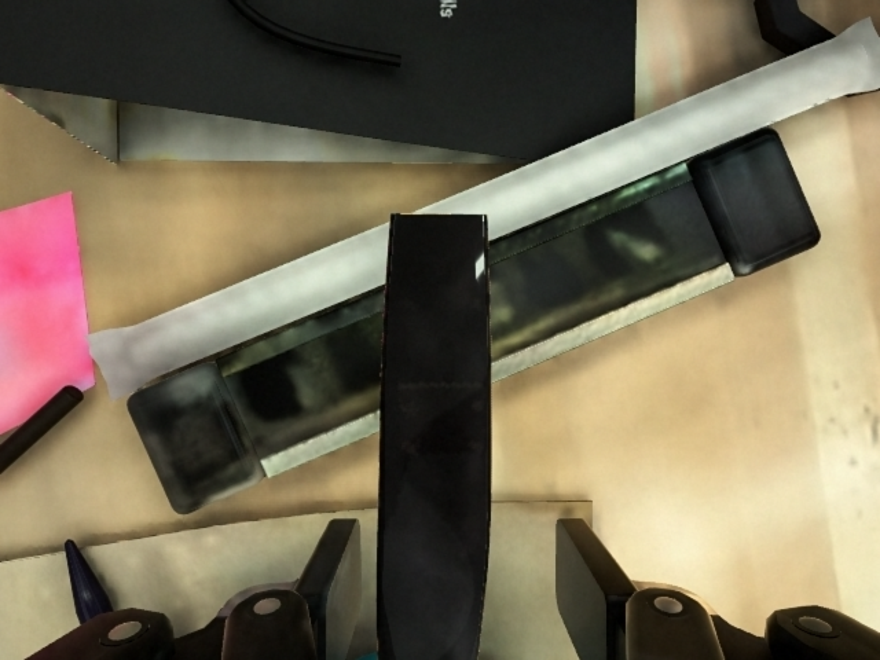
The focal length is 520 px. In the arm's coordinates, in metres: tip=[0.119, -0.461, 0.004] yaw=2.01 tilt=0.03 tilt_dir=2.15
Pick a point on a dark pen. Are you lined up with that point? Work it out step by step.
Dark pen: pixel (87, 598)
Where the gripper would land: (449, 492)
Gap right in the picture ~ -0.111 m
Gap up in the picture ~ -0.029 m
Picture right, in the arm's axes = (cos(yaw), sin(yaw)) = (cos(2.01), sin(2.01)) = (-0.425, 0.905)
Picture up, in the arm's axes = (-sin(yaw), cos(yaw)) = (-0.905, -0.425)
Move = gap right * picture right + gap up * picture up = -0.111 * (-0.425, 0.905) + (-0.029) * (-0.905, -0.425) = (0.073, -0.088) m
Target = tip + move = (0.119, -0.461) + (0.073, -0.088) = (0.192, -0.549) m
Length of the move = sqrt(0.073**2 + (-0.088)**2) = 0.114 m
Lined up (within 0.02 m)? 0.114 >= 0.02, so no
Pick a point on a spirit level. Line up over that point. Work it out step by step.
Spirit level: pixel (707, 246)
Where the gripper would land: (449, 492)
Gap right in the picture ~ 0.078 m
Gap up in the picture ~ 0.079 m
Picture right, in the arm's axes = (cos(yaw), sin(yaw)) = (cos(2.01), sin(2.01)) = (-0.425, 0.905)
Picture up, in the arm's axes = (-sin(yaw), cos(yaw)) = (-0.905, -0.425)
Move = gap right * picture right + gap up * picture up = 0.078 * (-0.425, 0.905) + 0.079 * (-0.905, -0.425) = (-0.105, 0.037) m
Target = tip + move = (0.119, -0.461) + (-0.105, 0.037) = (0.014, -0.424) m
Length of the move = sqrt((-0.105)**2 + 0.037**2) = 0.111 m
Already lined up (within 0.02 m)? 0.111 >= 0.02, so no
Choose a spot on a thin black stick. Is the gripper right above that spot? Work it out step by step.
Thin black stick: pixel (63, 407)
Where the gripper would land: (449, 492)
Gap right in the picture ~ -0.120 m
Gap up in the picture ~ 0.030 m
Picture right, in the arm's axes = (cos(yaw), sin(yaw)) = (cos(2.01), sin(2.01)) = (-0.425, 0.905)
Picture up, in the arm's axes = (-sin(yaw), cos(yaw)) = (-0.905, -0.425)
Move = gap right * picture right + gap up * picture up = -0.120 * (-0.425, 0.905) + 0.030 * (-0.905, -0.425) = (0.024, -0.121) m
Target = tip + move = (0.119, -0.461) + (0.024, -0.121) = (0.143, -0.582) m
Length of the move = sqrt(0.024**2 + (-0.121)**2) = 0.123 m
Lined up (within 0.02 m)? 0.123 >= 0.02, so no
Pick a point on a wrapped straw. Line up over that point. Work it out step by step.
Wrapped straw: pixel (777, 83)
Where the gripper would land: (449, 492)
Gap right in the picture ~ 0.095 m
Gap up in the picture ~ 0.128 m
Picture right, in the arm's axes = (cos(yaw), sin(yaw)) = (cos(2.01), sin(2.01)) = (-0.425, 0.905)
Picture up, in the arm's axes = (-sin(yaw), cos(yaw)) = (-0.905, -0.425)
Move = gap right * picture right + gap up * picture up = 0.095 * (-0.425, 0.905) + 0.128 * (-0.905, -0.425) = (-0.156, 0.032) m
Target = tip + move = (0.119, -0.461) + (-0.156, 0.032) = (-0.037, -0.429) m
Length of the move = sqrt((-0.156)**2 + 0.032**2) = 0.159 m
Already lined up (within 0.02 m)? 0.159 >= 0.02, so no
